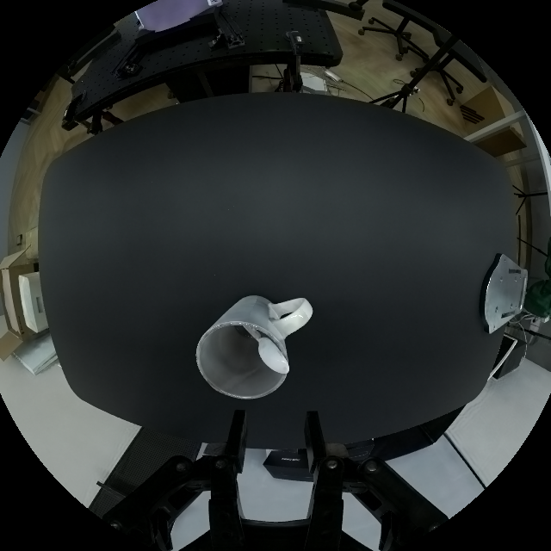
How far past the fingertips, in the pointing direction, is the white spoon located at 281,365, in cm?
5.5 cm
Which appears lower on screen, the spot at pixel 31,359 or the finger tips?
the finger tips
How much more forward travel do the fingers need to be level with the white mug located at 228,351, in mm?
124 mm
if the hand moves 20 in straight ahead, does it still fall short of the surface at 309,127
no
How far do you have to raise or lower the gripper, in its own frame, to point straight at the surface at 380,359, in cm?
down 8.1 cm
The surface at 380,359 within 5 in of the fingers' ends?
no
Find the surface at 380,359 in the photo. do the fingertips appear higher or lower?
lower
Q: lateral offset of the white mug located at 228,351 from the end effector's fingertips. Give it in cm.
left 5.7 cm
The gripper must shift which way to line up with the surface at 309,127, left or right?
right
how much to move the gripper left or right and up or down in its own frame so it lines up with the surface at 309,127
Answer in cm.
right 5.2 cm, then up 29.5 cm
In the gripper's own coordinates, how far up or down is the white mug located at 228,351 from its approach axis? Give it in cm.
down 1.8 cm
